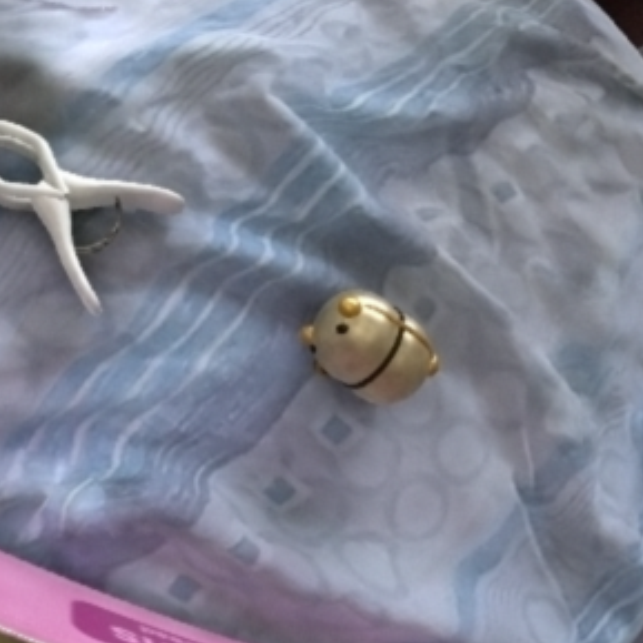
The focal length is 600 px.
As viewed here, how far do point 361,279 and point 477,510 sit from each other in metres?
0.11

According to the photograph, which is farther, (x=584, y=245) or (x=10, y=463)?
(x=584, y=245)

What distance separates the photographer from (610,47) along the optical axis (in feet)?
1.07

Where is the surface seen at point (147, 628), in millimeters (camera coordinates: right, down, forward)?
(-53, 99, 170)

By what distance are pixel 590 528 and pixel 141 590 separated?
0.20 metres

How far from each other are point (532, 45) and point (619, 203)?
0.324 ft

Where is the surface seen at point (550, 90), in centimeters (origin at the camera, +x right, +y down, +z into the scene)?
(12.8, -12.6, 30.0)

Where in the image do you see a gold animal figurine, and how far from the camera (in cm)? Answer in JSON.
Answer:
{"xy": [345, 334], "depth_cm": 20.3}

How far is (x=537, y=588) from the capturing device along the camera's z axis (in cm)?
25.9

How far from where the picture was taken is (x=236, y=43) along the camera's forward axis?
0.23 metres

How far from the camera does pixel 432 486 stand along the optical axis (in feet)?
0.81

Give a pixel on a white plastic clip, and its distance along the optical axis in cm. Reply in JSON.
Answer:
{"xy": [56, 194], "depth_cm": 18.5}

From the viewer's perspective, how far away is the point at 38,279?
0.20m

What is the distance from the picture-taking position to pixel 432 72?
0.28m

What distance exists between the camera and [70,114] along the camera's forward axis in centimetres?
20.7

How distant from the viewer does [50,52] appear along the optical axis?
0.680 feet

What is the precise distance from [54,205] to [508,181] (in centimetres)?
20.4

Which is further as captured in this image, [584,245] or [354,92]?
[584,245]

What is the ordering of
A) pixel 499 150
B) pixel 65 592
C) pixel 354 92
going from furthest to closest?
pixel 499 150
pixel 354 92
pixel 65 592
